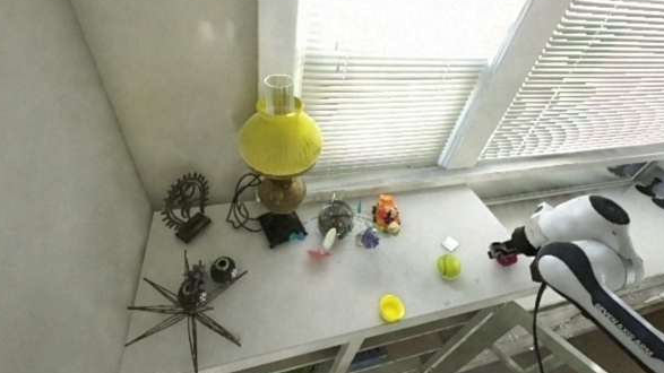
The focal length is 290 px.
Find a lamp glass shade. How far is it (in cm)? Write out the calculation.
Location: (286, 139)
Opposite edges: (240, 135), (322, 135)
Apparent size = 322 - 240 = 82 px
Real size ≈ 19.2 cm
Depth = focal length × real size / apparent size = 290 × 19.2 / 82 = 67.9 cm
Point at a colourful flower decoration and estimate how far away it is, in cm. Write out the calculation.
Location: (329, 226)
Opposite edges: (320, 236), (350, 205)
Apparent size = √((350 - 320)² + (236 - 205)²) = 43 px
Real size ≈ 13.2 cm
Depth = focal length × real size / apparent size = 290 × 13.2 / 43 = 89.0 cm
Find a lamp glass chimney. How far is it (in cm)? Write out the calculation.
Location: (277, 85)
Opposite edges: (279, 74), (279, 115)
Apparent size = 115 - 74 = 41 px
Real size ≈ 9.2 cm
Depth = focal length × real size / apparent size = 290 × 9.2 / 41 = 65.1 cm
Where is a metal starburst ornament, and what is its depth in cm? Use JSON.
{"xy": [192, 312], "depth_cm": 59.0}
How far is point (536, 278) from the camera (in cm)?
66.5
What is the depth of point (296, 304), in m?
0.752
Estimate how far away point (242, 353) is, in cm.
65.7
